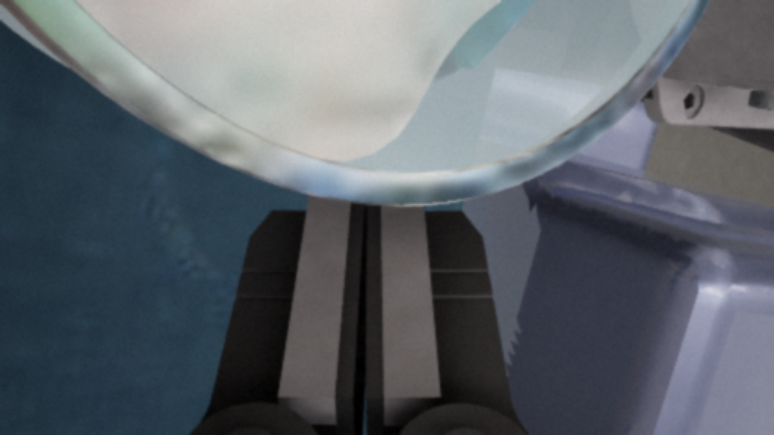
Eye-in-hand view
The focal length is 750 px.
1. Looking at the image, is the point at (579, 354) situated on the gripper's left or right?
right
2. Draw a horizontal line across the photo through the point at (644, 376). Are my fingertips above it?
yes
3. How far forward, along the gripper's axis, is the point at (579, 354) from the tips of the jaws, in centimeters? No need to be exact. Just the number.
24
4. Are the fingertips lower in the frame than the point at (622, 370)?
no
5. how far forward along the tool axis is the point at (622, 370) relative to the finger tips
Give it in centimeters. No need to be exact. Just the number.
21
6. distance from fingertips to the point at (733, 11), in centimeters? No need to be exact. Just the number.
27
